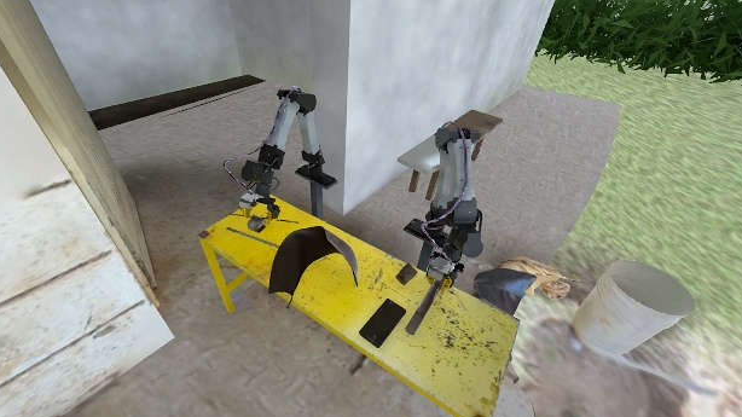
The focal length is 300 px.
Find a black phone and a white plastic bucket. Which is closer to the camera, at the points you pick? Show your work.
Black phone: pixel (388, 312), depth ≈ 89.2 cm
White plastic bucket: pixel (625, 313), depth ≈ 142.8 cm
Depths: 89.2 < 142.8
Answer: black phone
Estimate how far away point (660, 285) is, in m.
1.53
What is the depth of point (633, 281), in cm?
161.6
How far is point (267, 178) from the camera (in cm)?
112.2
